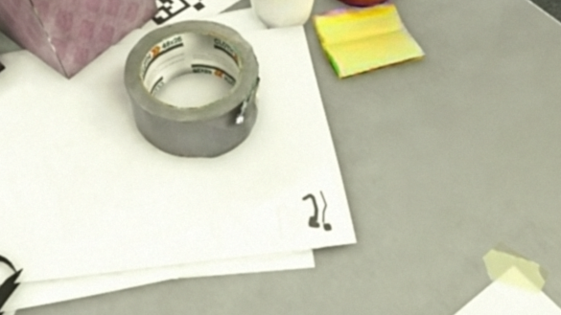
(1) If I'm looking through this camera, how far away is the grey duct tape roll?
Solution: The depth is 44.5 centimeters.
(2) Which has the larger distance to the camera, the white paper cup at (275, 2) or the paper sheet at (42, 296)?
Solution: The white paper cup is further.
(3) how wide would u say the grey duct tape roll is
Solution: My estimate is 10.0 centimeters.
(4) From the camera, how far is the yellow sticky notes?
Solution: The camera is 53.8 centimeters from the yellow sticky notes.
